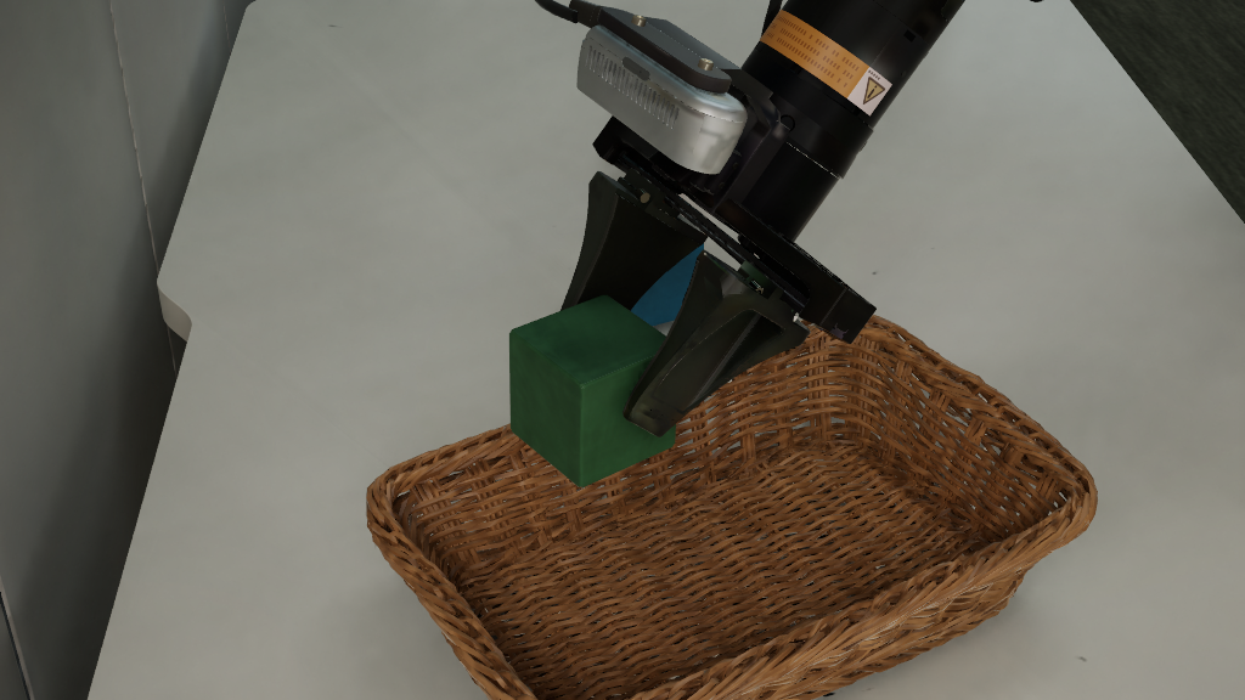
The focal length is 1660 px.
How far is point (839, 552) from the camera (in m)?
0.786
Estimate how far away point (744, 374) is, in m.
0.835
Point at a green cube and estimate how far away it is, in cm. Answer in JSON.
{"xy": [582, 398], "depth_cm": 63.2}
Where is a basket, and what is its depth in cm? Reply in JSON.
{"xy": [987, 555], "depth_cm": 71.1}
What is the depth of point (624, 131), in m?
0.700
